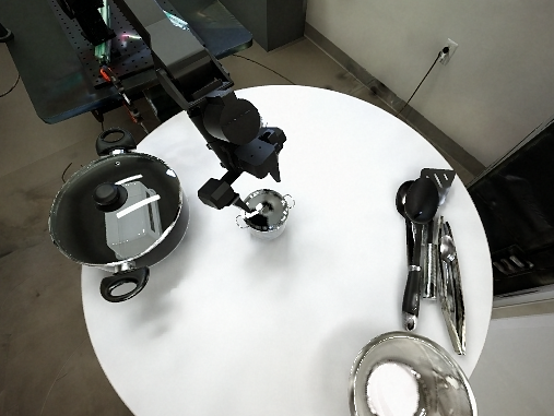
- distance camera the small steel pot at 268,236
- 60.1 cm
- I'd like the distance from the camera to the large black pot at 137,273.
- 48.3 cm
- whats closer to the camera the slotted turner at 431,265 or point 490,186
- The slotted turner at 431,265
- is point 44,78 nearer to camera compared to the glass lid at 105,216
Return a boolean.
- False
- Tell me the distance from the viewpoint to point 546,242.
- 77.5 cm
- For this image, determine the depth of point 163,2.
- 83.9 cm
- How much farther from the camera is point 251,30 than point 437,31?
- 70.0 cm
